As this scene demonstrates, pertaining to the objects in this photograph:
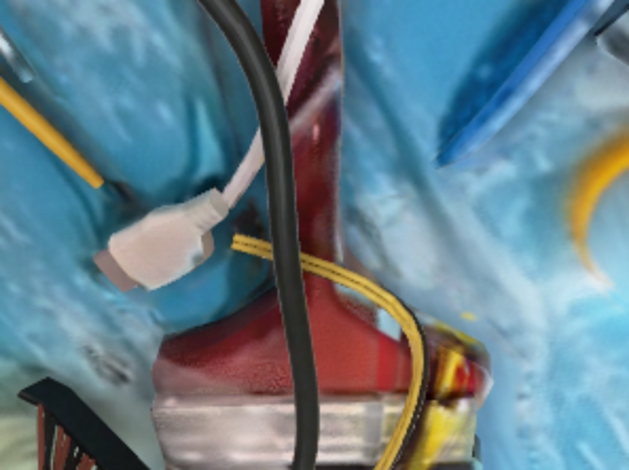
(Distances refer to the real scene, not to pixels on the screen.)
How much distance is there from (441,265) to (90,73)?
11.2cm

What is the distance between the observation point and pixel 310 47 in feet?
0.722

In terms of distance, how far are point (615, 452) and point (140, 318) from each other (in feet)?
0.549

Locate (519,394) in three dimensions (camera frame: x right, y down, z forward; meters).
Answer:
(0.068, 0.053, 0.297)

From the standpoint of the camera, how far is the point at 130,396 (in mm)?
308

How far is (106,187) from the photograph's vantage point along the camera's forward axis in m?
0.261

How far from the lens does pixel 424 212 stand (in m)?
0.259

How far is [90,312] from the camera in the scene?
0.288 meters

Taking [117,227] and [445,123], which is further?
[117,227]

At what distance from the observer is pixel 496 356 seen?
0.945 feet

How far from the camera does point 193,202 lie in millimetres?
249

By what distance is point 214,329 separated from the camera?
28.2 centimetres

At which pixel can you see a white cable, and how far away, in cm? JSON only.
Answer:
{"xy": [151, 255], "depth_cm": 25.7}

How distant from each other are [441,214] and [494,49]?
0.052m

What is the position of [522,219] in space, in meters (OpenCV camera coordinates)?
(0.060, -0.005, 0.258)

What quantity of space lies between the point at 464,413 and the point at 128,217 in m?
0.118

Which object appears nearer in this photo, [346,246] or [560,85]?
[560,85]

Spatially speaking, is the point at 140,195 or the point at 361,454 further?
the point at 361,454
